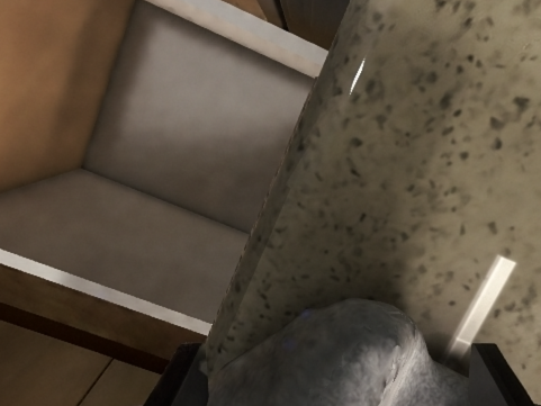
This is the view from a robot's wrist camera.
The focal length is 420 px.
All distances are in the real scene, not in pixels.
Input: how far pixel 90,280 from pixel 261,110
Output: approx. 30.1 centimeters
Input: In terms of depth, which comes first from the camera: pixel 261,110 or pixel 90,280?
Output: pixel 90,280
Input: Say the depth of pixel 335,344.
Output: approx. 12.7 centimeters
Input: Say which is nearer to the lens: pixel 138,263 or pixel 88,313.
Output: pixel 138,263
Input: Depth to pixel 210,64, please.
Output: approx. 55.9 centimeters
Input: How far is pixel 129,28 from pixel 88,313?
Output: approx. 84.2 centimeters
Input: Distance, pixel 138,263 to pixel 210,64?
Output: approx. 27.5 centimeters
